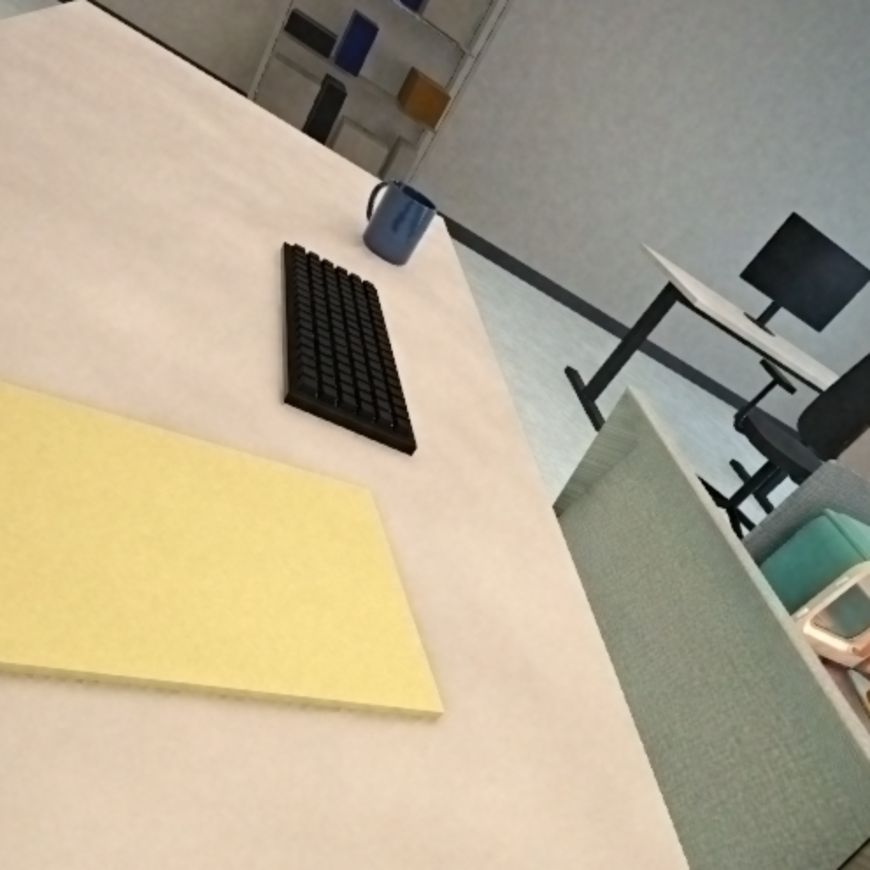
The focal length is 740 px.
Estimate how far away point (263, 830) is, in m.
0.338
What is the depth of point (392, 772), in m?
0.402
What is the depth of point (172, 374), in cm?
57.3
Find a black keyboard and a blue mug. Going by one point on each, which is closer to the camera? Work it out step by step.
Black keyboard: pixel (328, 381), depth ≈ 66.1 cm
Blue mug: pixel (386, 239), depth ≈ 108.1 cm
Comparison: 66.1 < 108.1
Answer: black keyboard
